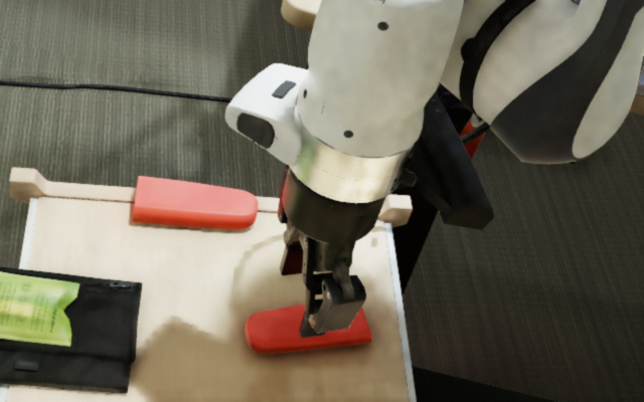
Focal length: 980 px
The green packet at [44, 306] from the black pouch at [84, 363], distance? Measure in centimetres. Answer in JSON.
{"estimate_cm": 5.8}

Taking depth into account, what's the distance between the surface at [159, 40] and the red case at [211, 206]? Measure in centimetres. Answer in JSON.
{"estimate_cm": 131.2}

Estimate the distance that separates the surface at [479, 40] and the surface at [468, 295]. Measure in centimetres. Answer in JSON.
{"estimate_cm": 126.3}

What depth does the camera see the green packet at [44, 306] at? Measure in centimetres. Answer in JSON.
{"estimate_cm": 80.8}

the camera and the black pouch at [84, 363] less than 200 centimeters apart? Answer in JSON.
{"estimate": true}

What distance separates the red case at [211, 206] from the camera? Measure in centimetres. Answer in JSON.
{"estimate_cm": 91.5}

